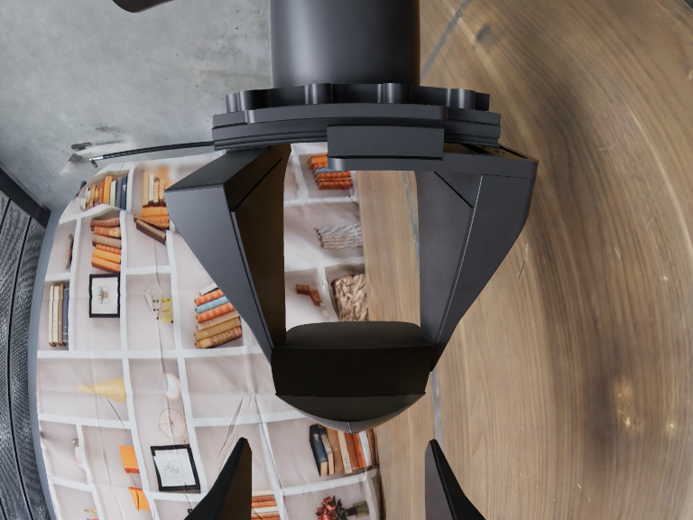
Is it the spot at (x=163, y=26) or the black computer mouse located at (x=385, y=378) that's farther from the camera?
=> spot at (x=163, y=26)
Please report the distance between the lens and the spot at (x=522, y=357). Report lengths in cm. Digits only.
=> 25.3
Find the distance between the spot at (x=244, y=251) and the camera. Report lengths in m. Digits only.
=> 0.083
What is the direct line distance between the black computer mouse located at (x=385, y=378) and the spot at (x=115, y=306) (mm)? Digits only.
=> 724
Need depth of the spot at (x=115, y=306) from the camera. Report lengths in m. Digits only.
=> 0.549
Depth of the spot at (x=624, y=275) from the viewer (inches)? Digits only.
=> 6.0
